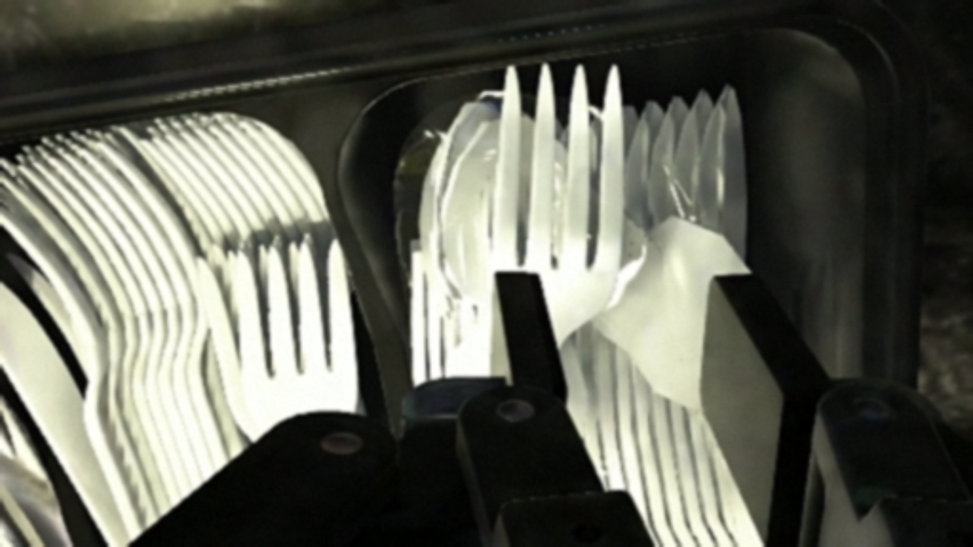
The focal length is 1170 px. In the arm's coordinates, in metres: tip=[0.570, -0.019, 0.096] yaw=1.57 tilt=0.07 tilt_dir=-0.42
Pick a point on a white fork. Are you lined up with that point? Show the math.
White fork: pixel (571, 293)
Spot straight below the gripper: (578, 156)
Gap right in the image: about 0.000 m
Gap up in the image: about -0.028 m
Image right, in the arm's axes = (cos(yaw), sin(yaw)) = (cos(1.57), sin(1.57)) = (0.001, 1.000)
Image up, in the arm's axes = (-sin(yaw), cos(yaw)) = (-1.000, 0.001)
Move = gap right * image right + gap up * image up = 0.000 * (0.001, 1.000) + (-0.028) * (-1.000, 0.001) = (0.028, 0.000) m
New position = tip + move = (0.570, -0.019) + (0.028, 0.000) = (0.598, -0.019) m
Distance to move = sqrt(0.028^2 + 0.000^2) = 0.028 m
Lined up (within 0.02 m)? 0.028 >= 0.02, so no
